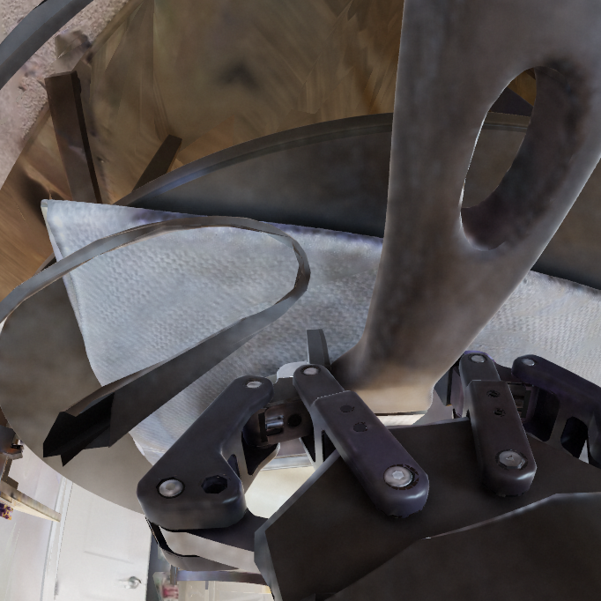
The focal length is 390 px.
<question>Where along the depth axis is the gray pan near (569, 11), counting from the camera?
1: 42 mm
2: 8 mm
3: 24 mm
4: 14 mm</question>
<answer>3: 24 mm</answer>
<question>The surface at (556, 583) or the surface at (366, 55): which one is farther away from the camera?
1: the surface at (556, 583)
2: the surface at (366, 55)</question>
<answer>2: the surface at (366, 55)</answer>
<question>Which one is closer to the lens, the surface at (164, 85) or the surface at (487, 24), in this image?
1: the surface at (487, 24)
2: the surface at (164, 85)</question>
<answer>1: the surface at (487, 24)</answer>
